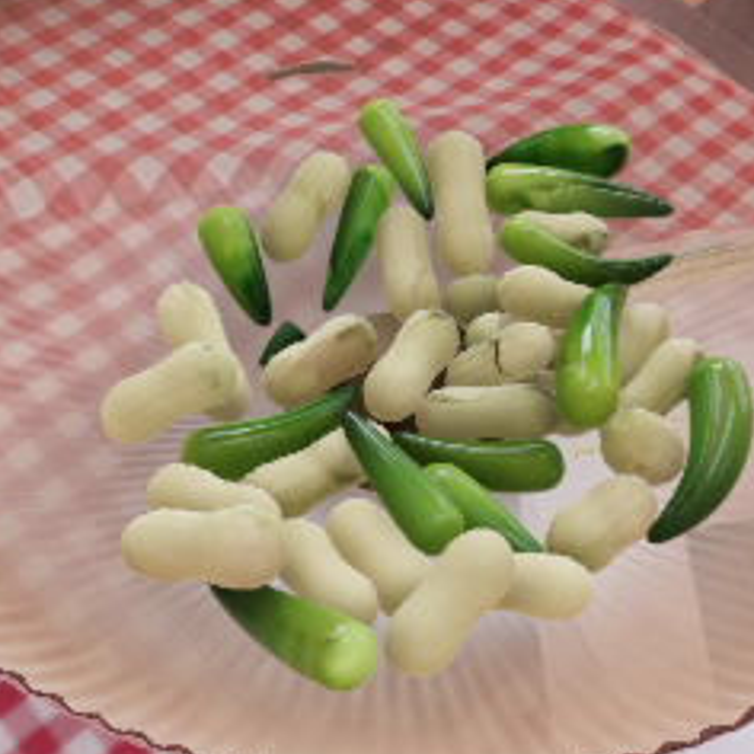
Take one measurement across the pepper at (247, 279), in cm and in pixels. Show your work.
Physical size ≈ 3.4 cm
Edge pixels: (212, 208), (269, 322)
Size in the image = √((269 - 212)² + (322 - 208)²) = 127 px
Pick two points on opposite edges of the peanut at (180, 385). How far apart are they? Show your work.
Physical size ≈ 3.5 cm
Edge pixels: (102, 426), (232, 358)
Size in the image = √((232 - 102)² + (426 - 358)²) = 147 px
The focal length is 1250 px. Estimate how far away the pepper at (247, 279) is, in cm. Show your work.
Depth = focal length × physical size / size in the image = 1250 × 3.4 / 127 = 33.5 cm
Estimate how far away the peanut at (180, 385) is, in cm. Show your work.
Depth = focal length × physical size / size in the image = 1250 × 3.5 / 147 = 29.8 cm
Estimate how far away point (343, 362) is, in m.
0.322
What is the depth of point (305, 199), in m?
0.342
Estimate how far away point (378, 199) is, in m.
0.349
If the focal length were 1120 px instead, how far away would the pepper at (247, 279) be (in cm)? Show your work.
Depth = focal length × physical size / size in the image = 1120 × 3.4 / 127 = 30.0 cm
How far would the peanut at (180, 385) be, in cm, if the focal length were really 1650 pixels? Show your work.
Depth = focal length × physical size / size in the image = 1650 × 3.5 / 147 = 39.3 cm
